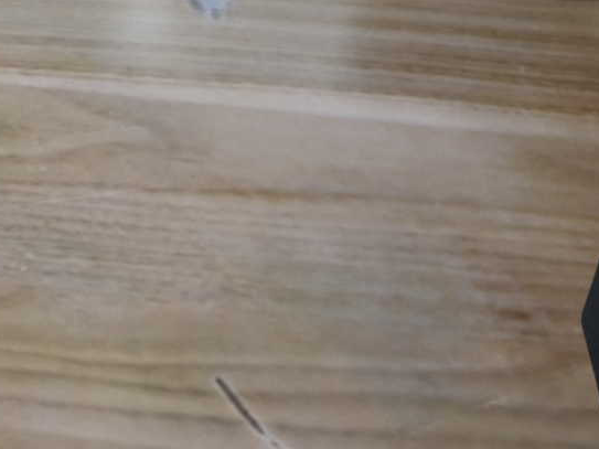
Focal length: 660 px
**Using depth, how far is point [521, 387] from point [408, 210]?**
6.8 cm

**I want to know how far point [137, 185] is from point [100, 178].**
1.4 cm

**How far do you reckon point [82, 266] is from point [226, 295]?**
5.0 cm

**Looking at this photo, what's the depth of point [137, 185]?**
23.5 cm

